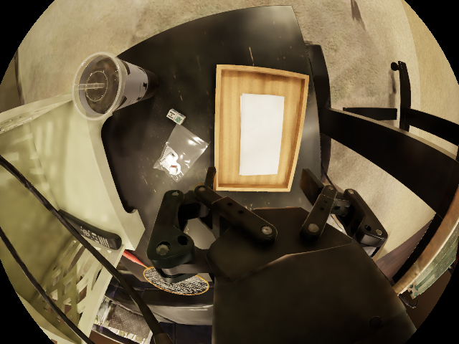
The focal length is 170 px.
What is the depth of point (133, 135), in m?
0.326
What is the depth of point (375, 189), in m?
0.896
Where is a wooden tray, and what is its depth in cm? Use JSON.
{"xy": [226, 120], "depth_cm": 31.1}
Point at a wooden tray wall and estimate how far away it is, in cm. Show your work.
Pixel: (270, 186)
Edges: (218, 186), (286, 188)
Size in pixels = √((286 - 218)² + (188 - 186)²) = 68 px
Actual size ≈ 15.3 cm
Depth = focal length · actual size / size in pixels = 170 · 15.3 / 68 = 38.2 cm
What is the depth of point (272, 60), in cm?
26.5
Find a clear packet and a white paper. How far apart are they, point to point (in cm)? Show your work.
Clear packet: at (178, 154), depth ≈ 33.1 cm
White paper: at (265, 126), depth ≈ 31.2 cm
Gap across the image ≈ 18.1 cm
Depth gap = 33.1 - 31.2 = 1.9 cm
Distance = √(gap across the image² + depth gap²) = √(18.1² + 1.9²) = 18.2 cm
